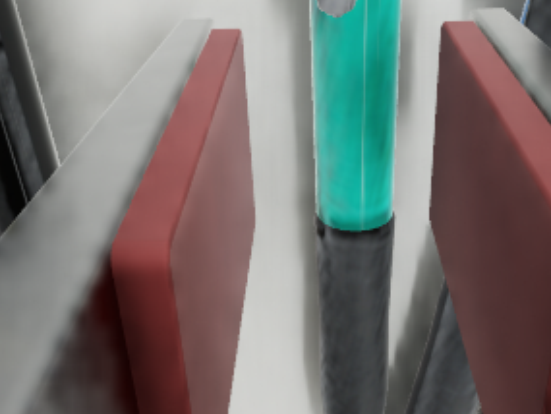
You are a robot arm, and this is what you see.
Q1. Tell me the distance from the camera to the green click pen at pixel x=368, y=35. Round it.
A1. Approximately 0.08 m.

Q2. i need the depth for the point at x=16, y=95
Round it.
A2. Approximately 0.09 m.

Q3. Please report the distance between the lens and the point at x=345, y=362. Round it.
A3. Approximately 0.10 m.

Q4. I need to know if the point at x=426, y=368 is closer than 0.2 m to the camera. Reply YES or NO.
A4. YES.

